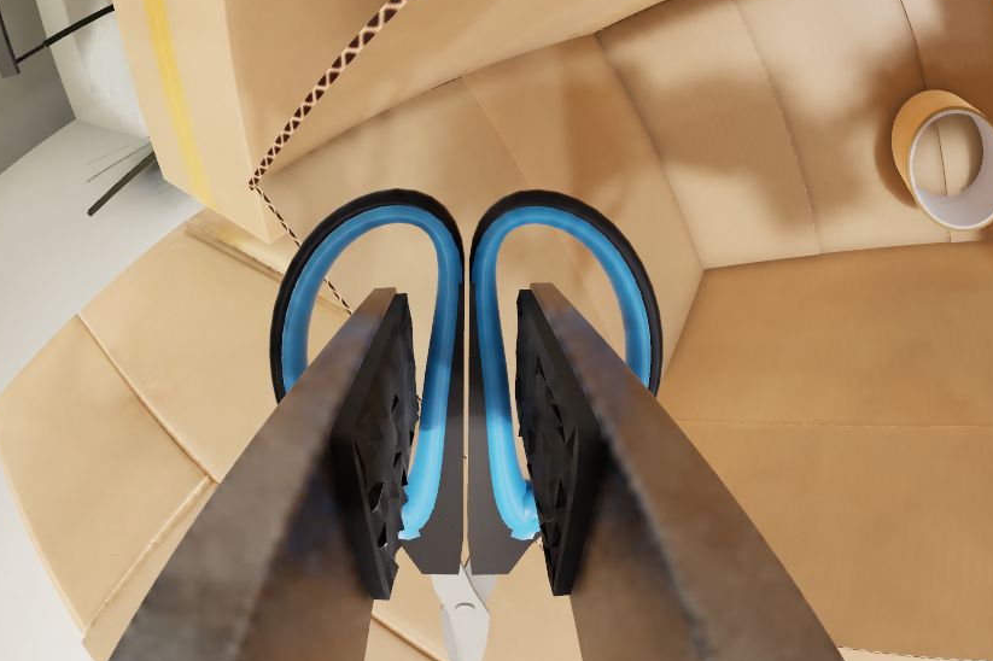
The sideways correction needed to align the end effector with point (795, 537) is 15.6 centimetres to the right.
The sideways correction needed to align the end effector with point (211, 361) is 24.2 centimetres to the left.
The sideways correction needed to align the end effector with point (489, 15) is 0.7 centimetres to the right.
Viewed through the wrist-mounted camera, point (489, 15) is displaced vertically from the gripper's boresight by 7.7 centimetres up.
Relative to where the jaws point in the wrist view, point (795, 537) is 10.9 centimetres down.
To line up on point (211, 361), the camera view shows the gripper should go down.
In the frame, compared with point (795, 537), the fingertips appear higher.
